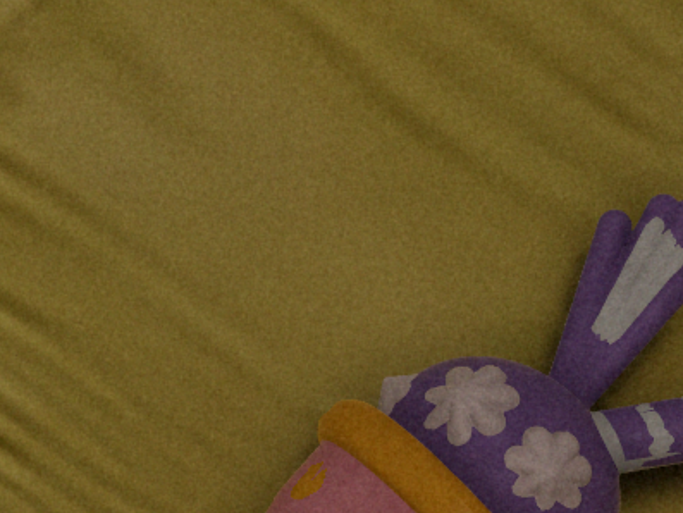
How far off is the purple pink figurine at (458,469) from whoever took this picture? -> 35.3 inches.
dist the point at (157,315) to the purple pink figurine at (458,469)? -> 2.6 inches.
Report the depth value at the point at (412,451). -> 35.2 inches.
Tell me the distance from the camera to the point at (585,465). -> 35.4 inches.
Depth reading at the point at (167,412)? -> 36.9 inches.
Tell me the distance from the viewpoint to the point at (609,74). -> 37.7 inches.
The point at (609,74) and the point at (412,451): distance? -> 3.5 inches.
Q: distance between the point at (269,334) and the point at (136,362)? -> 0.8 inches.
